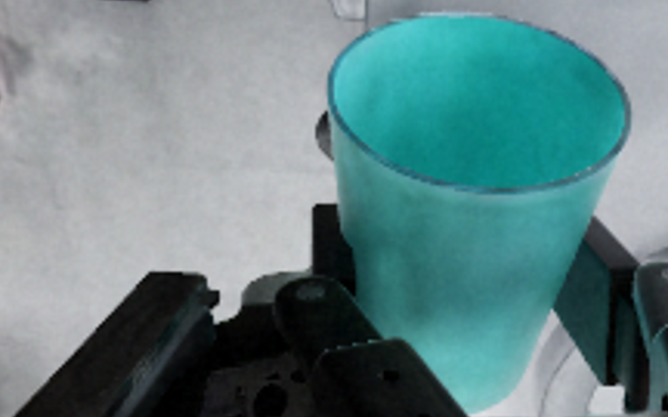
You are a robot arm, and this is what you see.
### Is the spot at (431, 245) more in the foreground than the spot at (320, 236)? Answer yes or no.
yes

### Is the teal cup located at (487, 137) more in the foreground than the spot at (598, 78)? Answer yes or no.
no

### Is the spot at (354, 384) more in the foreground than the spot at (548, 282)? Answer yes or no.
yes

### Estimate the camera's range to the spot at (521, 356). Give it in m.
0.157

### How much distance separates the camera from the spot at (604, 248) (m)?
0.143

